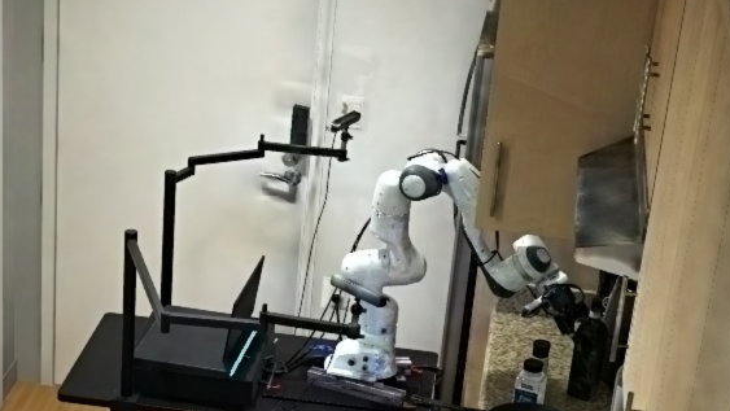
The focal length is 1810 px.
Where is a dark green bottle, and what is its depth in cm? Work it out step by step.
Location: (589, 376)
Edge pixels: (581, 400), (595, 312)
Size in pixels = sqrt((595 - 581)**2 + (400 - 312)**2) = 89 px
True size ~ 27.0 cm
Distance from the camera = focal length * true size / size in pixels = 1810 * 27.0 / 89 = 549.1 cm
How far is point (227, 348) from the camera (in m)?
5.259
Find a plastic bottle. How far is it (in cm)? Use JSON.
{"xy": [536, 383], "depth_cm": 507.4}
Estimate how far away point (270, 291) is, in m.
6.764
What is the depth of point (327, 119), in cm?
644.7
